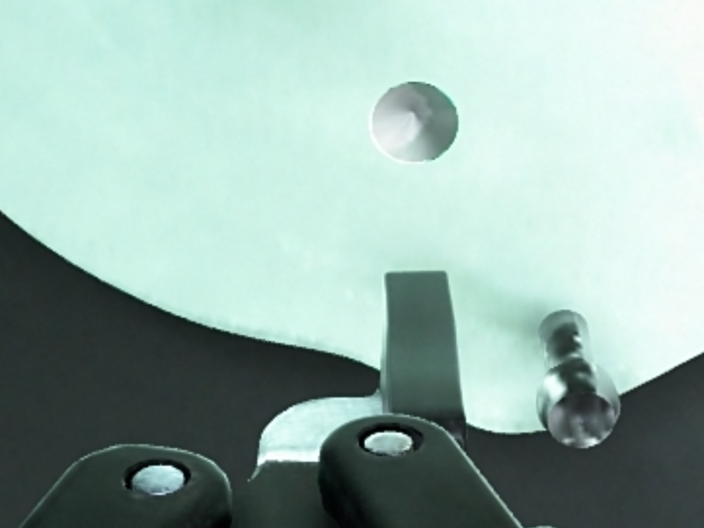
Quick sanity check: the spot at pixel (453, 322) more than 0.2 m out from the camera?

no

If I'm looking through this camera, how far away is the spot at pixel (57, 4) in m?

0.214

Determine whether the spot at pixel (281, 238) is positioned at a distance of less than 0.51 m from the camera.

yes

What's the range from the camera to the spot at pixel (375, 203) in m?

0.228

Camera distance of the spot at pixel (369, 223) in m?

0.230

